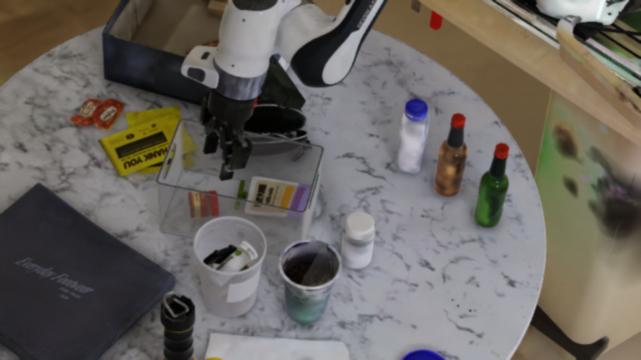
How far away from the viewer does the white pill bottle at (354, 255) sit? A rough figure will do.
Close to 8 ft.
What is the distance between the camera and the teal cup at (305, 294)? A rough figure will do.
About 8 ft from the camera.
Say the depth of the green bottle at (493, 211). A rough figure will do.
It's 9 ft away.
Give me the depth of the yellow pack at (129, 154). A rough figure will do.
Estimated at 9 ft.
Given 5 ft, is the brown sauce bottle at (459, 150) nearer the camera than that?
no
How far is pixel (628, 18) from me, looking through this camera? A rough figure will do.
Roughly 10 ft from the viewpoint.
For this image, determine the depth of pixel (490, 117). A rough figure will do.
Its depth is about 9 ft.
